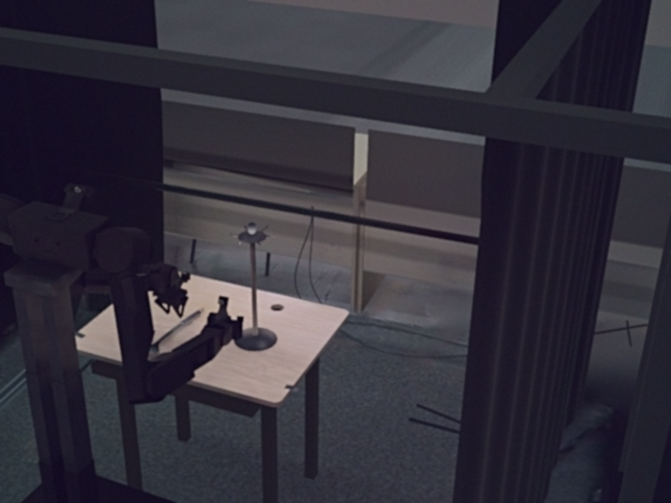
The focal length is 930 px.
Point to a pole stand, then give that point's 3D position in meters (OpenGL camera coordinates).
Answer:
(251, 336), at (-0.284, -0.286, -3.140)

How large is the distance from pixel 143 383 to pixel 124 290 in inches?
9.81

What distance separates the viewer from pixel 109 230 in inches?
97.03

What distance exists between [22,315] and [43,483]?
1.964 ft

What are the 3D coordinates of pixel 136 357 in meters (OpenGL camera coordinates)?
(-0.517, -0.276, -2.428)

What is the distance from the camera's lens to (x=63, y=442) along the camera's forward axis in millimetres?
2714

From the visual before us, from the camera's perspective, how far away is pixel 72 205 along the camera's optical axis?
8.456 feet

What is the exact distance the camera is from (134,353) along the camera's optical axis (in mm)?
2431

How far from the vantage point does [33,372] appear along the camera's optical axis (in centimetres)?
263.9

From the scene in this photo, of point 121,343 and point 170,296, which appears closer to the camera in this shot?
point 121,343

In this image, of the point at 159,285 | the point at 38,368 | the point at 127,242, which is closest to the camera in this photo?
the point at 127,242

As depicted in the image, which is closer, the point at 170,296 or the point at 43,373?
the point at 43,373

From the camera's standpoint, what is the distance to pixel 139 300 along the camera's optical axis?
2.462m

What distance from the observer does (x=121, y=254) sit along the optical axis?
2.452 metres

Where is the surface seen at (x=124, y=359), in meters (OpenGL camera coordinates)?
(-0.555, -0.284, -2.456)

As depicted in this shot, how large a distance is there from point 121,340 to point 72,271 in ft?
0.781

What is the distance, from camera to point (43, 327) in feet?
8.594

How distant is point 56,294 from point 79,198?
0.925 ft
